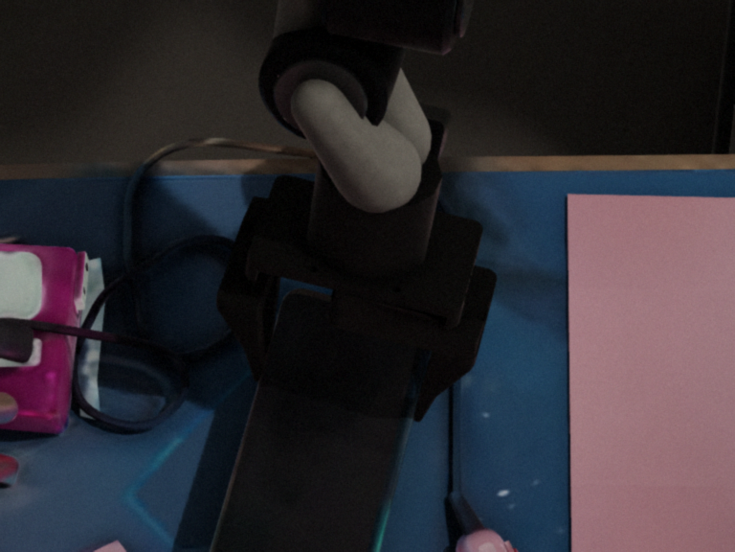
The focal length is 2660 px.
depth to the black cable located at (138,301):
135 cm.
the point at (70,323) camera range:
132 cm.
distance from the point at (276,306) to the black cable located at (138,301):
8 cm.
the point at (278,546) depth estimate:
127 cm.
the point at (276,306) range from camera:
130 cm.
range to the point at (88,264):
134 cm.
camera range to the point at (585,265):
136 cm.
